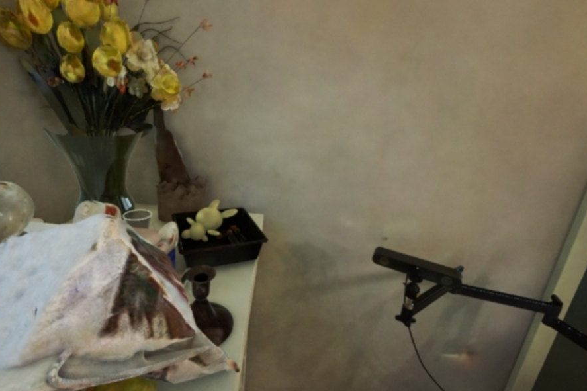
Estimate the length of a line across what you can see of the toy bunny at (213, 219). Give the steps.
True span ≈ 12.4 cm
Edges: (184, 238), (230, 209)
Apparent span = sqrt((230 - 184)^2 + (238 - 209)^2) = 54 px
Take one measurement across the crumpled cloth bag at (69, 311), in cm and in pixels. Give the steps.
True span ≈ 13.7 cm
Edges: (55, 225), (82, 388)
Apparent span = sqrt((82 - 55)^2 + (388 - 225)^2) = 165 px
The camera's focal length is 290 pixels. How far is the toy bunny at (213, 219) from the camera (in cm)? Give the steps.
Depth = focal length * true span / apparent span = 290 * 12.4 / 54 = 66.6 cm
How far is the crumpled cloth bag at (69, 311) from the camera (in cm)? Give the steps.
Depth = focal length * true span / apparent span = 290 * 13.7 / 165 = 24.1 cm
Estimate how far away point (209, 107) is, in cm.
73.8
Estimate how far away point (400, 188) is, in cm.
78.9
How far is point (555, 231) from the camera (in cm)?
81.4
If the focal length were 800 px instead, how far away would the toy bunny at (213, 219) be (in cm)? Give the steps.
Depth = focal length * true span / apparent span = 800 * 12.4 / 54 = 183.7 cm
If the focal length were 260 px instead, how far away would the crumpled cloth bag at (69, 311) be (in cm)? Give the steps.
Depth = focal length * true span / apparent span = 260 * 13.7 / 165 = 21.6 cm
